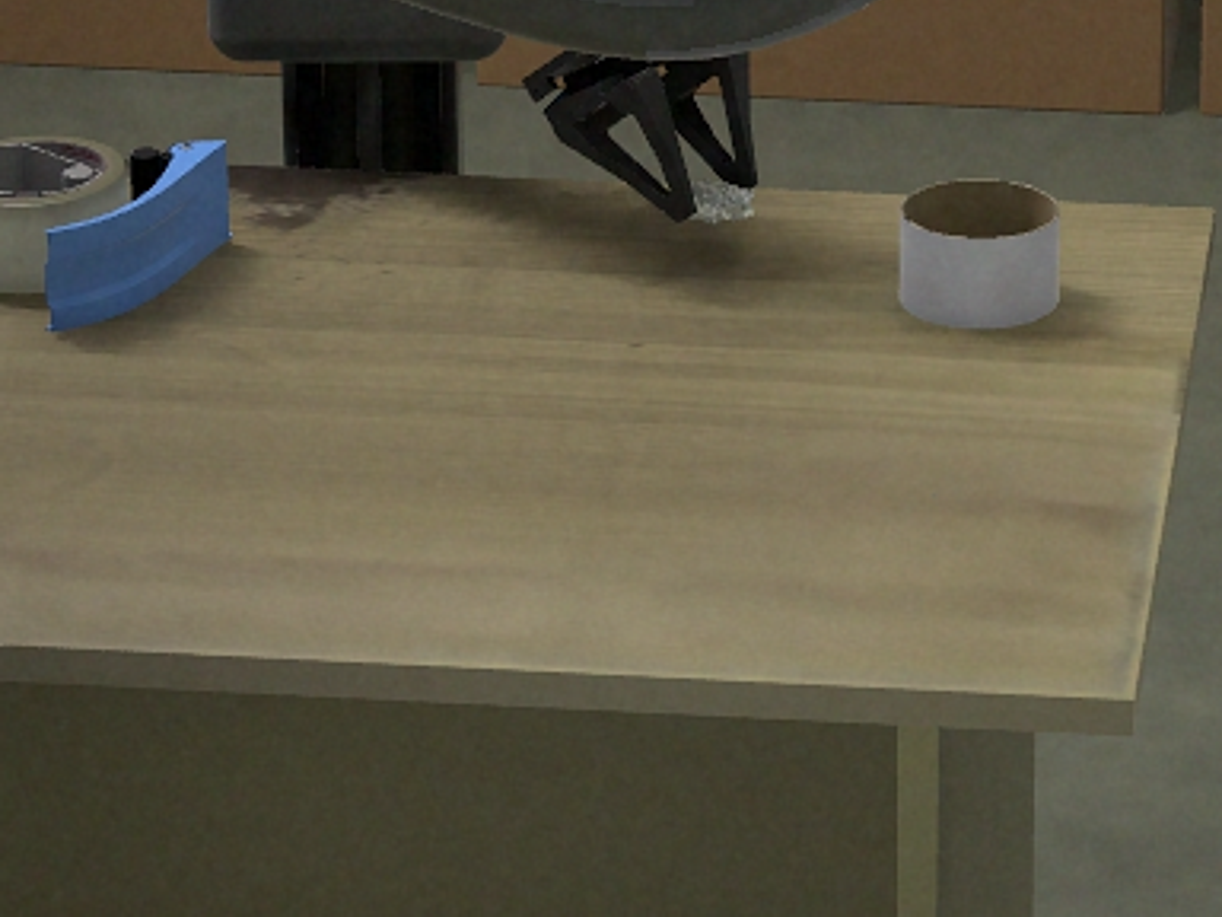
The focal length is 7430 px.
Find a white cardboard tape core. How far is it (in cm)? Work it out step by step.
Position in the image: (1000, 246)
Endpoints: (901, 253), (1059, 253)
Size in pixels = 1059 − 901 = 158 px
Actual size ≈ 7.9 cm
Depth = focal length × actual size ÷ size in pixels = 7430 × 7.9 ÷ 158 = 371.5 cm
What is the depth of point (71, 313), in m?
3.66
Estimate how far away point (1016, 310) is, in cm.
368.1
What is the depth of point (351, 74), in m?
4.32
